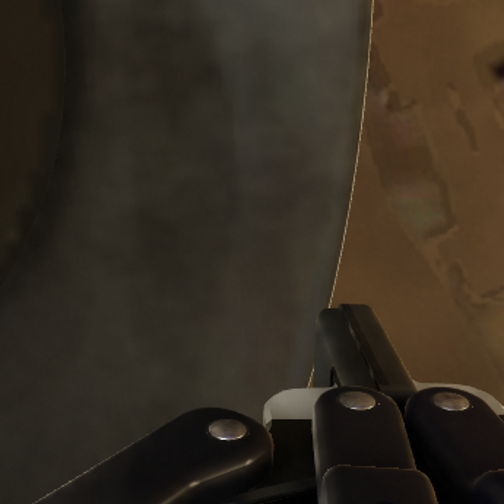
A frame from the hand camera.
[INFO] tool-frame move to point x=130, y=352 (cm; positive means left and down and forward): [4.5, 4.4, 9.4]
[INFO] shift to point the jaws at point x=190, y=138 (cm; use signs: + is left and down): [2.7, -2.3]
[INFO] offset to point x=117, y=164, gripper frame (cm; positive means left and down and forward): [4.8, -1.5, 9.4]
